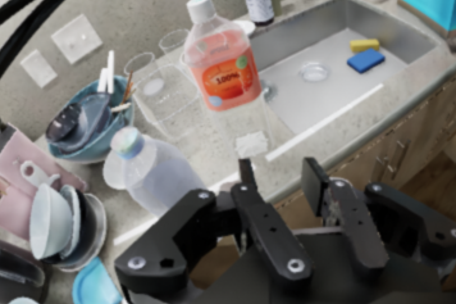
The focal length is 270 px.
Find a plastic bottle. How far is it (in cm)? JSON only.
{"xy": [222, 51], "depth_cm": 32.2}
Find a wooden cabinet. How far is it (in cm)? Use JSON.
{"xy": [414, 128], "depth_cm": 64.6}
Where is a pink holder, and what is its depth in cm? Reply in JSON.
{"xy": [16, 218], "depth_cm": 45.5}
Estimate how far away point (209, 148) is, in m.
0.559
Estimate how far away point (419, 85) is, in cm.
48.6
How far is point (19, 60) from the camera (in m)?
0.626
